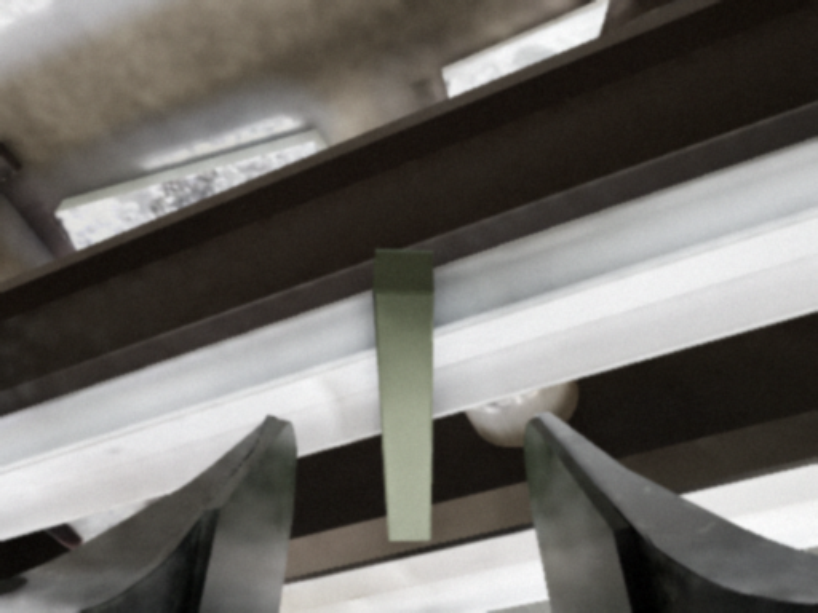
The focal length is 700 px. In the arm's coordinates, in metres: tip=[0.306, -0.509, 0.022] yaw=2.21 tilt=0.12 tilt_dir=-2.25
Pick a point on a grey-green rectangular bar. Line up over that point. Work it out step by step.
Grey-green rectangular bar: pixel (406, 458)
Going straight down, the gripper lands at: (406, 376)
Offset right in the picture ≈ 0.000 m
Offset up in the picture ≈ -0.029 m
Picture right, in the arm's axes = (cos(yaw), sin(yaw)) = (cos(2.21), sin(2.21)) = (-0.597, 0.803)
Picture up, in the arm's axes = (-sin(yaw), cos(yaw)) = (-0.803, -0.597)
Move = offset right × picture right + offset up × picture up = 0.000 × (-0.597, 0.803) + (-0.029) × (-0.803, -0.597) = (0.023, 0.017) m
Goal = tip + move = (0.306, -0.509) + (0.023, 0.017) = (0.329, -0.492) m
Length of the move = √(0.023² + 0.017²) = 0.029 m
Already lined up (within 0.02 m)? 0.029 ≥ 0.02, so no
